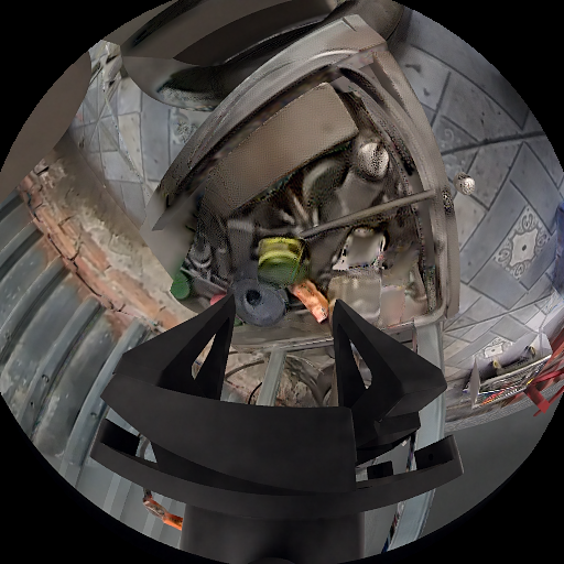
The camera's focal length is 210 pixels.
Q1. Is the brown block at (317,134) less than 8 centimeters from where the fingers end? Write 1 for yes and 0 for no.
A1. 0

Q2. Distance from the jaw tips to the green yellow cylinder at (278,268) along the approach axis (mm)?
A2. 54 millimeters

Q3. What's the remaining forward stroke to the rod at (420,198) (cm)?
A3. 2.6 centimeters

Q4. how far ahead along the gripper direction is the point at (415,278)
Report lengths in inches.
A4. 2.7 inches

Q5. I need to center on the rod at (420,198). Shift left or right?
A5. Right

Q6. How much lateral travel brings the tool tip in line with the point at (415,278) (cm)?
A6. Right 13.6 centimeters

